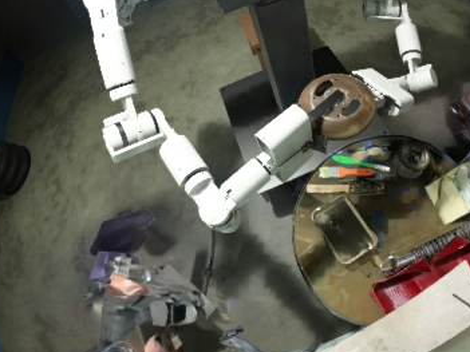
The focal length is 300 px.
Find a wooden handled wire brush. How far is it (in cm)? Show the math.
Location: (367, 188)
Edges: (306, 188), (384, 188)
Apparent size = 384 − 306 = 78 px
Actual size ≈ 22.5 cm
Depth = focal length × actual size / apparent size = 300 × 22.5 / 78 = 86.5 cm
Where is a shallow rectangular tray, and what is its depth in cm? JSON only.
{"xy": [351, 244], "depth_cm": 77.0}
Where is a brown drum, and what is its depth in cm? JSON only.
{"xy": [338, 125], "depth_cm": 55.6}
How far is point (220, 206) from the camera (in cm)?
51.6
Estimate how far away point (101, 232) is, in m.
1.309
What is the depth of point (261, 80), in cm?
135.9
